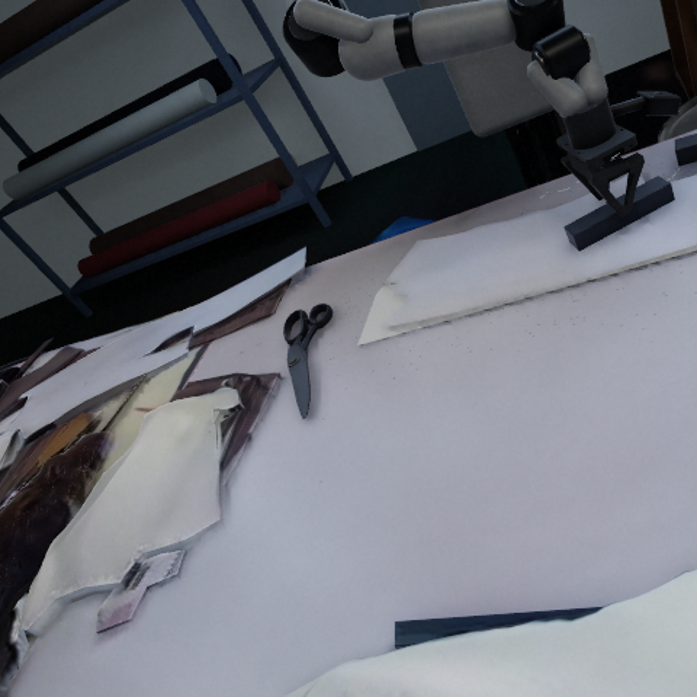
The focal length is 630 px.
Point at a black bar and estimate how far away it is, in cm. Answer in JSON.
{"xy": [596, 230], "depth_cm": 83.8}
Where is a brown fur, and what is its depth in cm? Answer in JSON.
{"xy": [35, 530], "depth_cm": 85.1}
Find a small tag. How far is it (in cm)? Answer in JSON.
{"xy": [128, 603], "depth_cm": 71.7}
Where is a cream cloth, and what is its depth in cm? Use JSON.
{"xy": [159, 471], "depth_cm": 82.3}
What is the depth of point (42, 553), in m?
0.834
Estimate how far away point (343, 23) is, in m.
0.774
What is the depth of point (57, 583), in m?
0.770
